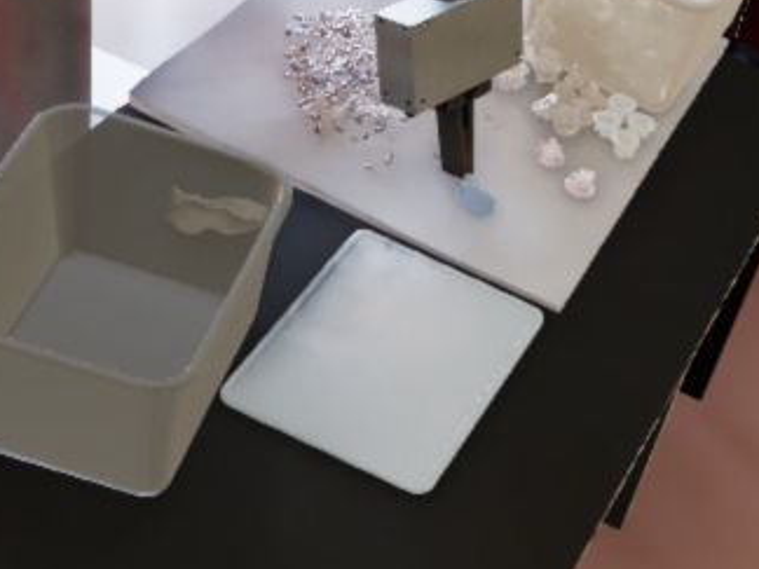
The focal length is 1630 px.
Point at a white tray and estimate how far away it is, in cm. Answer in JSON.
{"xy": [415, 326], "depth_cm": 141.3}
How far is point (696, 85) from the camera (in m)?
1.741
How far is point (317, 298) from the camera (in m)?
1.406
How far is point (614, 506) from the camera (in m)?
2.258
